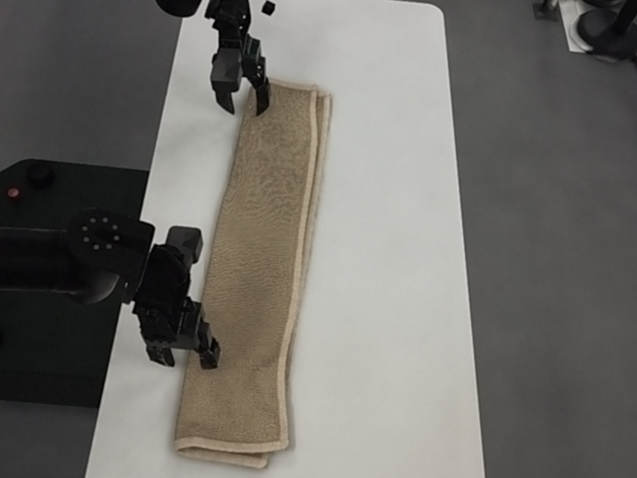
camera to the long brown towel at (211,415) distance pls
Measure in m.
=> 1.10
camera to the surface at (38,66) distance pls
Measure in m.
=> 2.53
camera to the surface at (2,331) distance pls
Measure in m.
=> 1.63
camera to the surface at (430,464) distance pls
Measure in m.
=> 1.11
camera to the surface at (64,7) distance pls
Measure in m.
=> 2.72
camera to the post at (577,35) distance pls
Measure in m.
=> 2.94
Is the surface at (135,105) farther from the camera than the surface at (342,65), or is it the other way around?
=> surface at (135,105)
